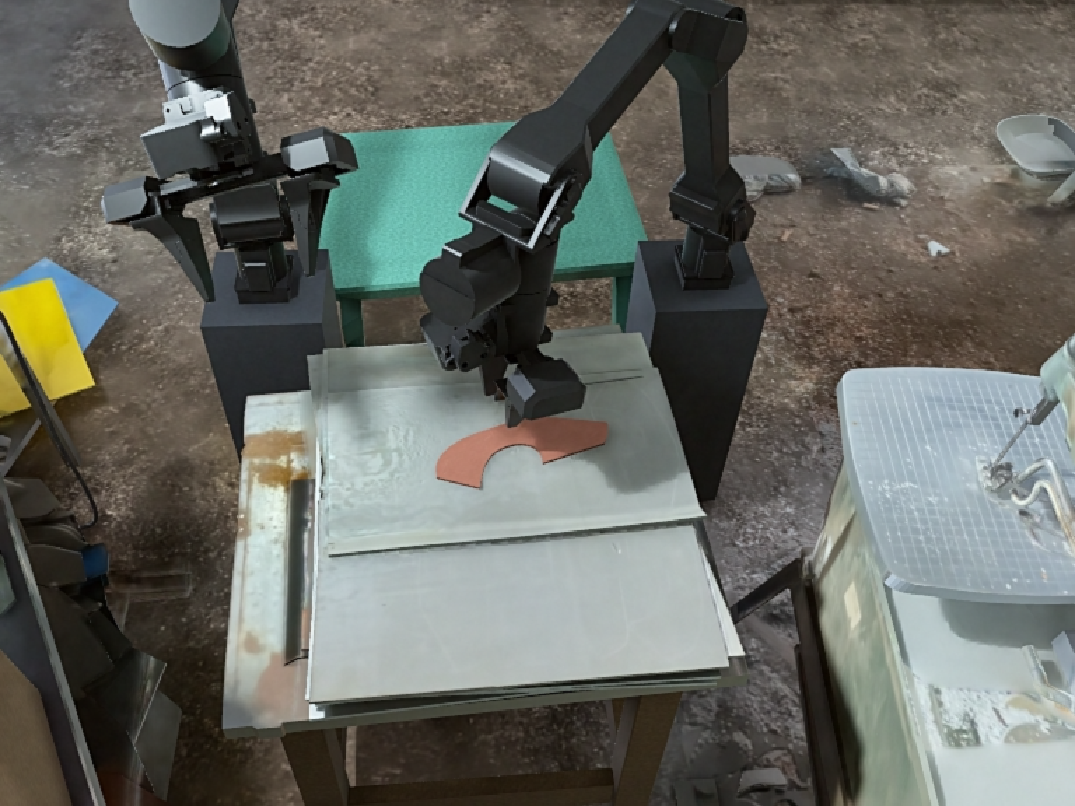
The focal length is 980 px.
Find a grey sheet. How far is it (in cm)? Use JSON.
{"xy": [589, 487], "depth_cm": 94.4}
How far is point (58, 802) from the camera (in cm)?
61.9
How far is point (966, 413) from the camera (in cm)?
95.2
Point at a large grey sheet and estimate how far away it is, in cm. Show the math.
Pixel: (627, 626)
Opposite edges: (317, 573), (697, 541)
Span in pixels = sqrt((697 - 317)**2 + (573 - 541)**2) = 381 px
Real span ~ 34.8 cm
Depth = focal length * real span / span in pixels = 980 * 34.8 / 381 = 89.5 cm
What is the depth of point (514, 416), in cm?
91.7
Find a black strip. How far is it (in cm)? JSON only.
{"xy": [300, 490], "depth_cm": 97.7}
